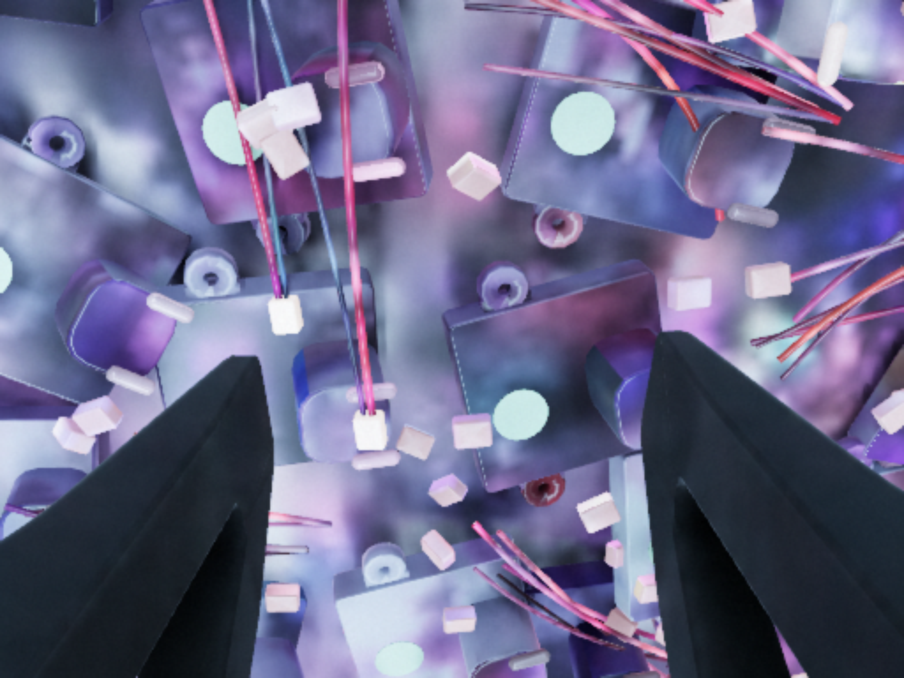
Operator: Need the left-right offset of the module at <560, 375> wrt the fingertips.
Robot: Right: 19 mm.
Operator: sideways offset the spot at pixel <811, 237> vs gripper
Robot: Right: 64 mm.
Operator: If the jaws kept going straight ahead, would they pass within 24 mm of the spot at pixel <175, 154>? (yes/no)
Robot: No.
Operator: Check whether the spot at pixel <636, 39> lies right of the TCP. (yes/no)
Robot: Yes.
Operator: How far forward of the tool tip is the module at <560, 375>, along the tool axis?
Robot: Roughly 53 mm.
